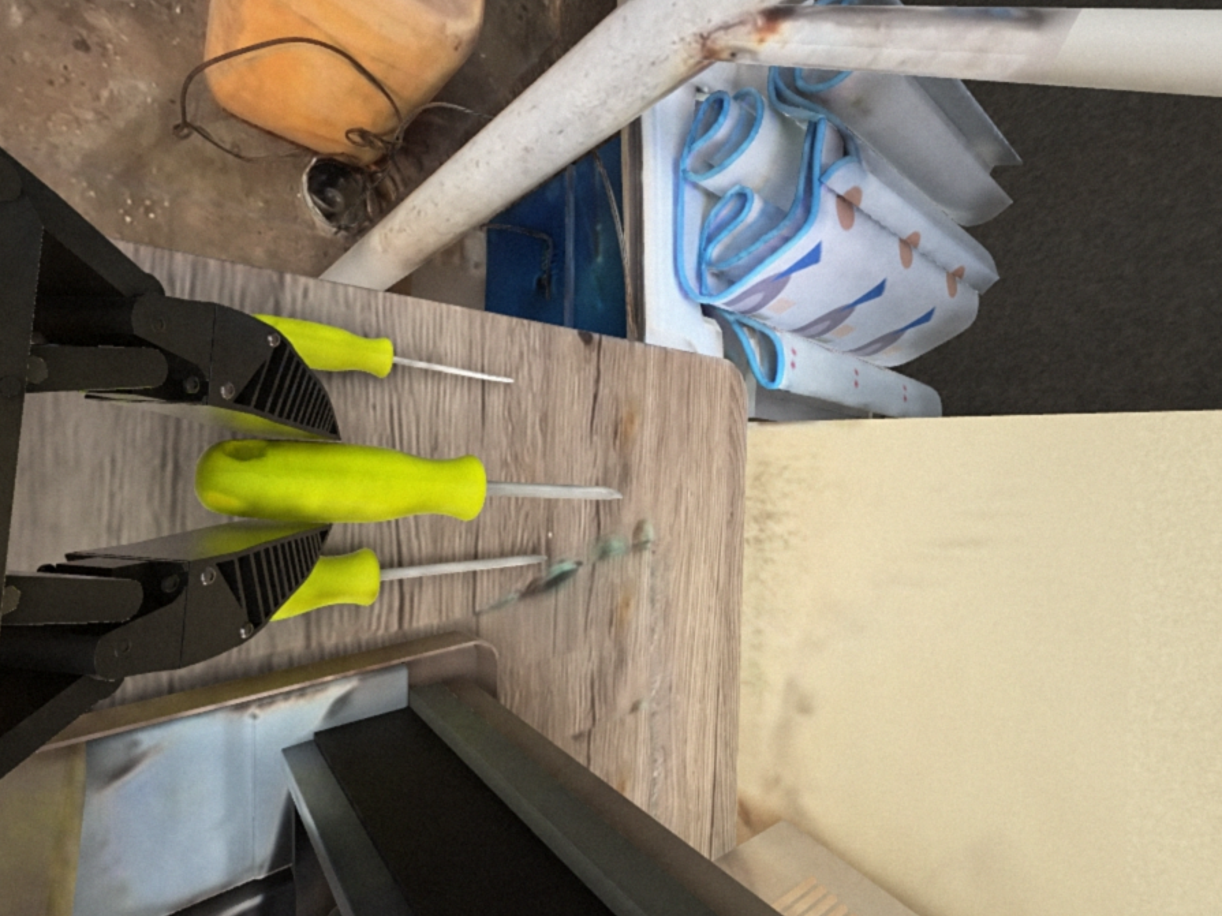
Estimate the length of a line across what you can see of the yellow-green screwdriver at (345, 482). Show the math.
True span ≈ 15.5 cm
Endpoints: (195, 476), (621, 495)
Span in pixels = √((621 − 195)² + (495 − 476)²) = 426 px
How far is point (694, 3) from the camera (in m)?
0.359
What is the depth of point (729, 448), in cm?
41.9
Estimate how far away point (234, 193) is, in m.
0.838
